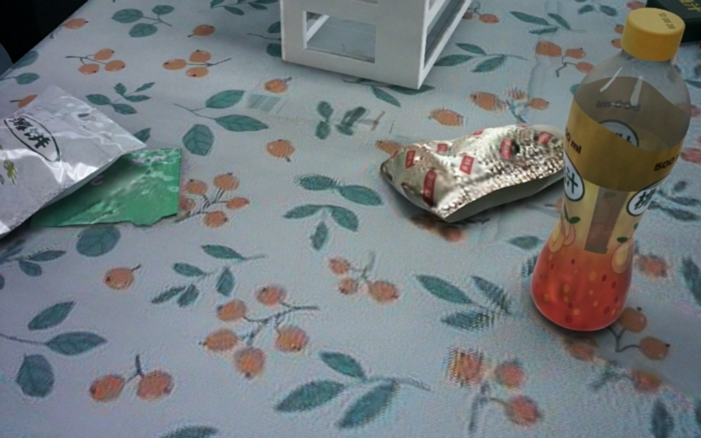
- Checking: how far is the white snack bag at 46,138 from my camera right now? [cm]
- 64.1 cm
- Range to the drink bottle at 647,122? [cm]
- 44.5 cm
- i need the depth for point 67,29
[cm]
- 86.7 cm
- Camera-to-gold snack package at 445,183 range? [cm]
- 63.0 cm
